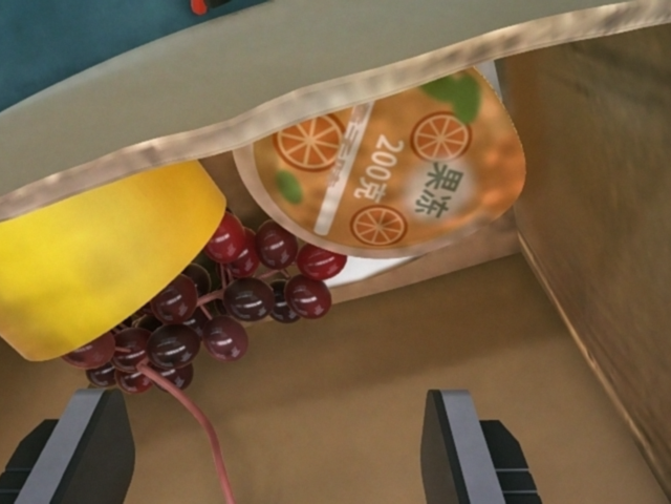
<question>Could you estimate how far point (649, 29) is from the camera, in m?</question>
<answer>Around 0.107 m</answer>
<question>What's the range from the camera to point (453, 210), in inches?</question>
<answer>Around 7.8 in</answer>
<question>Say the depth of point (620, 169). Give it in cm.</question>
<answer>Around 14.1 cm</answer>
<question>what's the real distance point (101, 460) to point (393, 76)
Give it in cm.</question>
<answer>Around 7.8 cm</answer>
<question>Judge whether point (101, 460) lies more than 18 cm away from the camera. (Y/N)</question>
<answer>N</answer>
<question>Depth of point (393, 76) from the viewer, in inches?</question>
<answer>Around 3.3 in</answer>
